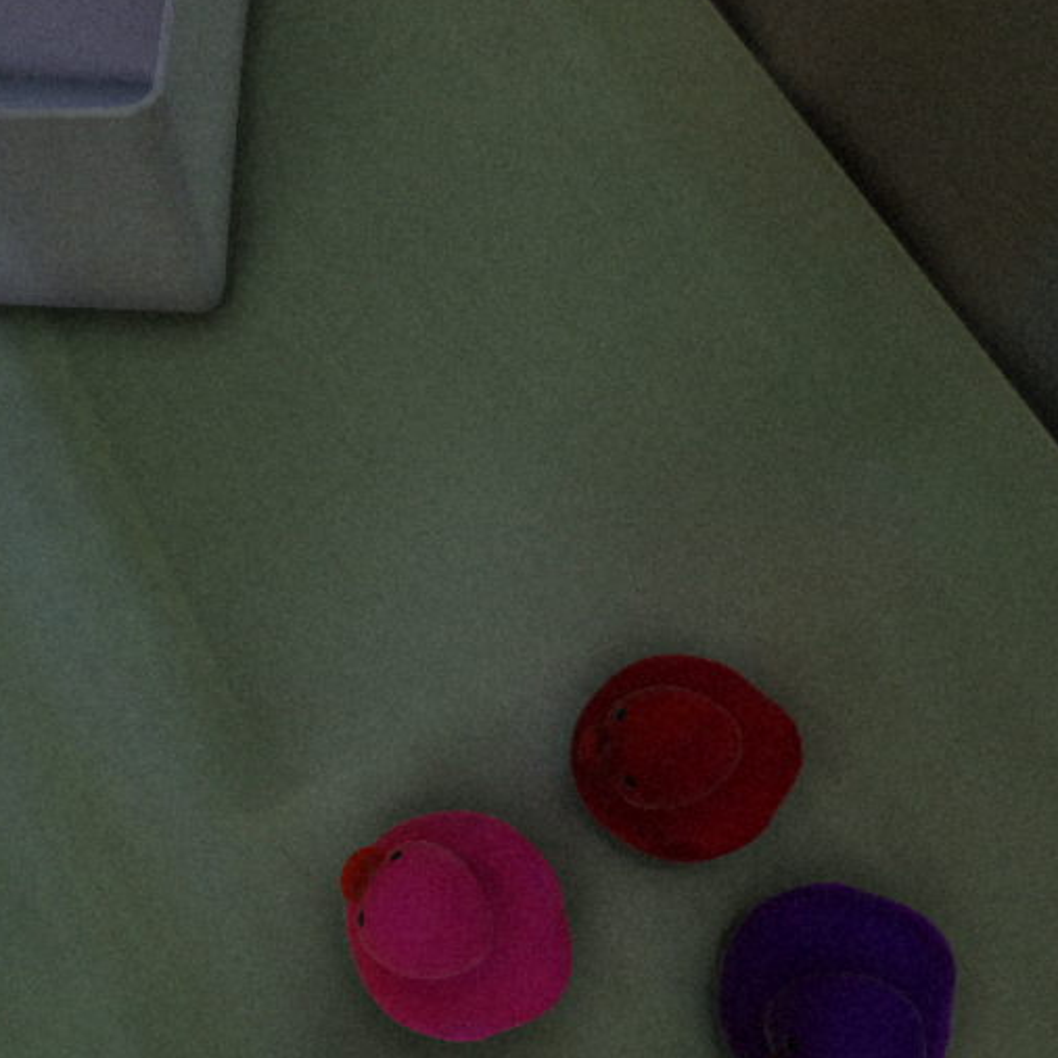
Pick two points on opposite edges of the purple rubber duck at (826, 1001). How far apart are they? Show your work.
Actual size ≈ 5.0 cm
Endpoints: (717, 1001), (952, 1001)
Size in the image = 952 - 717 = 235 px
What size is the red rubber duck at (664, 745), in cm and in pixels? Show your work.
Actual size ≈ 5.0 cm
Endpoints: (593, 692), (769, 824)
Size in the image = √((769 - 593)² + (824 - 692)²) = 220 px
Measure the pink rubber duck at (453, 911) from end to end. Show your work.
Actual size ≈ 4.9 cm
Endpoints: (432, 813), (481, 1039)
Size in the image = √((481 - 432)² + (1039 - 813)²) = 231 px
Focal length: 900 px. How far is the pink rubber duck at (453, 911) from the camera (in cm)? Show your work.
Depth = focal length × actual size / size in the image = 900 × 4.9 / 231 = 19.1 cm
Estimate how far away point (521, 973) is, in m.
0.193
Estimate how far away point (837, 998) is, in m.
0.176
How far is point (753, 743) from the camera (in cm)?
20.5
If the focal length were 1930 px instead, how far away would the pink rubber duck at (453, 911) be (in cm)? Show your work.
Depth = focal length × actual size / size in the image = 1930 × 4.9 / 231 = 40.9 cm
